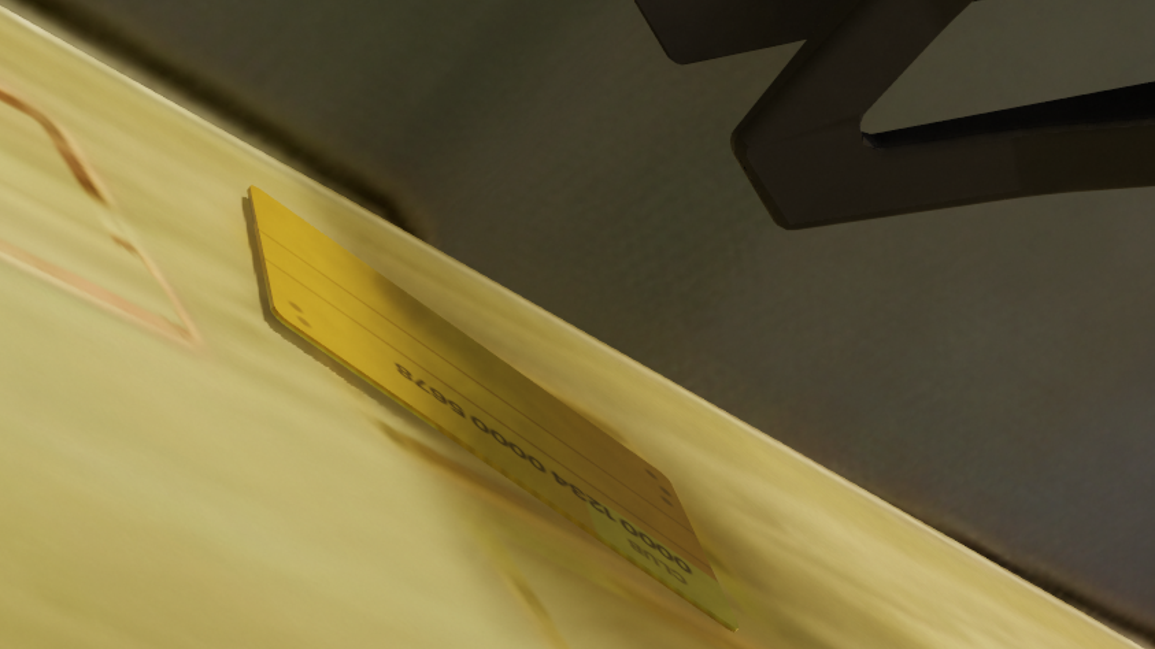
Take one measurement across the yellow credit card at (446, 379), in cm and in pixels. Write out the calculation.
Actual size ≈ 8.7 cm
Edge pixels: (257, 246), (711, 566)
Size in pixels = √((711 - 257)² + (566 - 246)²) = 555 px
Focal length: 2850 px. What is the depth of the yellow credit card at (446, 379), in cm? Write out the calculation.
Distance = focal length × actual size / size in pixels = 2850 × 8.7 / 555 = 44.7 cm
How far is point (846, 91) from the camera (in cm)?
34.9
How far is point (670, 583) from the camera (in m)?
0.415
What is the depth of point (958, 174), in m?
0.354
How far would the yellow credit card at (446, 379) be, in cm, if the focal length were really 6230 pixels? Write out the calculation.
Distance = focal length × actual size / size in pixels = 6230 × 8.7 / 555 = 97.7 cm
